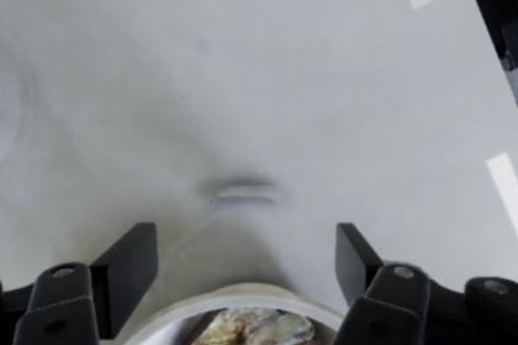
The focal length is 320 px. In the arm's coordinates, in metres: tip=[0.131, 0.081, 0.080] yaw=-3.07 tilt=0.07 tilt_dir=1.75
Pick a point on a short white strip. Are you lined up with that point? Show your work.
Short white strip: pixel (276, 194)
Spot straight below the gripper: (251, 192)
Error right in the picture ≈ 0.014 m
Error up in the picture ≈ 0.003 m
Picture right, in the arm's axes = (cos(yaw), sin(yaw)) = (cos(-3.07), sin(-3.07)) = (-0.997, -0.072)
Picture up, in the arm's axes = (-sin(yaw), cos(yaw)) = (0.072, -0.997)
Move = error right × picture right + error up × picture up = 0.014 × (-0.997, -0.072) + 0.003 × (0.072, -0.997) = (-0.014, -0.004) m
Goal = tip + move = (0.131, 0.081) + (-0.014, -0.004) = (0.117, 0.077) m
Distance to move = √((-0.014)² + (-0.004)²) = 0.015 m
Lined up (within 0.02 m)? 0.015 < 0.02, so yes
